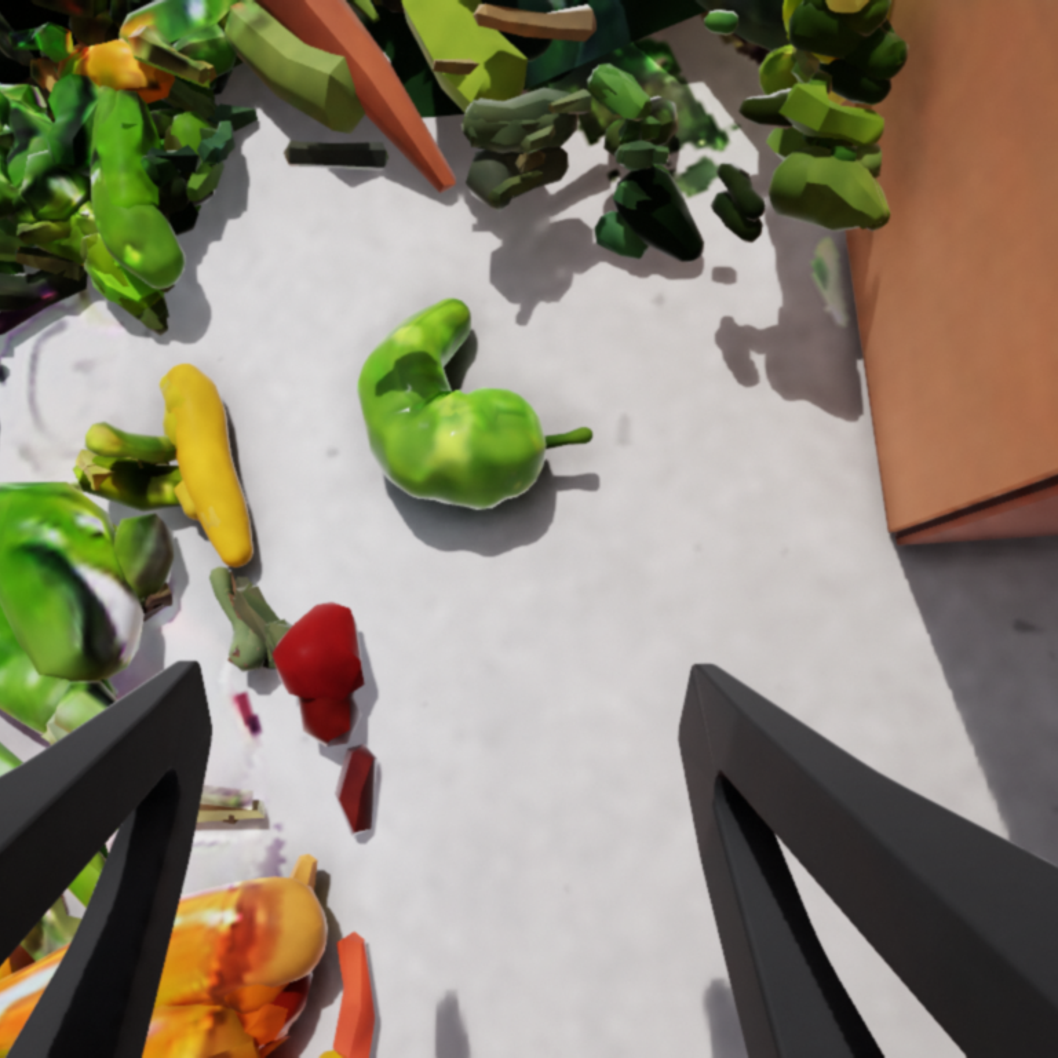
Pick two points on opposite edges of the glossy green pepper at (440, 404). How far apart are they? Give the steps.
Real size: about 5.8 cm
Edge pixels: (378, 343), (526, 490)
Size in pixels = sqrt((526 - 378)^2 + (490 - 343)^2) = 209 px
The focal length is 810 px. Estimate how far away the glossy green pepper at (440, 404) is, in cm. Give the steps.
Depth = focal length * real size / size in pixels = 810 * 5.8 / 209 = 22.5 cm
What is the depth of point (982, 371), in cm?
16.3
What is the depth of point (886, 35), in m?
0.170
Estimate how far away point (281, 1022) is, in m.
0.205
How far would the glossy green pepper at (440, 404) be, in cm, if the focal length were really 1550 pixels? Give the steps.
Depth = focal length * real size / size in pixels = 1550 * 5.8 / 209 = 43.0 cm
